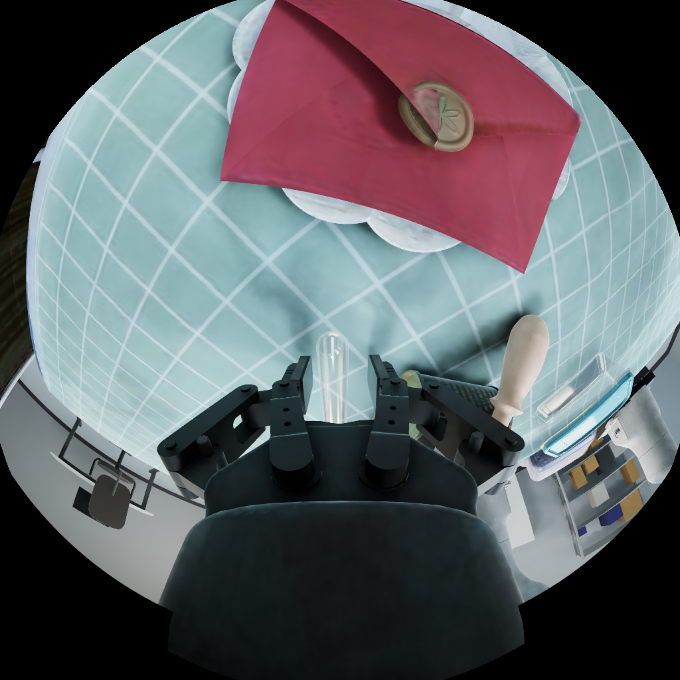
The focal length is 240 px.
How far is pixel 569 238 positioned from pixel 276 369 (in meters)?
0.24

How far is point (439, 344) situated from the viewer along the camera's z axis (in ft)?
0.53

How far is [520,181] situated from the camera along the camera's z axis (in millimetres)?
80

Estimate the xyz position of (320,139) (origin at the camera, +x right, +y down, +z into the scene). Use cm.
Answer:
(-0.8, -7.8, 7.3)

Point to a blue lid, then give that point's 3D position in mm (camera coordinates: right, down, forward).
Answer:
(570,439), at (293, 127, 194)

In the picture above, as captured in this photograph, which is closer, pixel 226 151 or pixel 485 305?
pixel 226 151

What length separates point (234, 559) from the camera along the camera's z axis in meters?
0.02

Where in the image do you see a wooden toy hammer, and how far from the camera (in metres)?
[534, 333], 0.126 metres

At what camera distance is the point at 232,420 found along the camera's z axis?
93 mm

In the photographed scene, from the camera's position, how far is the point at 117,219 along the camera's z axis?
0.10 meters

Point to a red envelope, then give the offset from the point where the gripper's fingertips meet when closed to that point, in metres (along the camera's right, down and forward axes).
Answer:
[324,87], offset (-0.006, -0.119, -0.098)

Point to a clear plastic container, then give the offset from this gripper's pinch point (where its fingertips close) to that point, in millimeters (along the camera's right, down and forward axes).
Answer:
[548, 412], offset (244, 64, 48)

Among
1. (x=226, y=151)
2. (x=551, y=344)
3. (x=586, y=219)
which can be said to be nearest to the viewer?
(x=226, y=151)

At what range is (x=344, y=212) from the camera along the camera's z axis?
10.2 cm

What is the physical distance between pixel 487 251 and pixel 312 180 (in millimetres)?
90

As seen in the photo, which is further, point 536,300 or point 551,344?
point 551,344

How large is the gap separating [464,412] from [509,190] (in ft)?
0.35

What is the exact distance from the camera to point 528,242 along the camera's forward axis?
0.10m

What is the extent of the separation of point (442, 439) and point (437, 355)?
0.08 m

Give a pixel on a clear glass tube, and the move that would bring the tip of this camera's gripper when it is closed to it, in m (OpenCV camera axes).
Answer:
[331,342], offset (-0.005, -0.020, -0.017)

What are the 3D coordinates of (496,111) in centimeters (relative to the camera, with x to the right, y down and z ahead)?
(6.6, -9.6, 5.5)

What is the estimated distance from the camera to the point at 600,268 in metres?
0.11
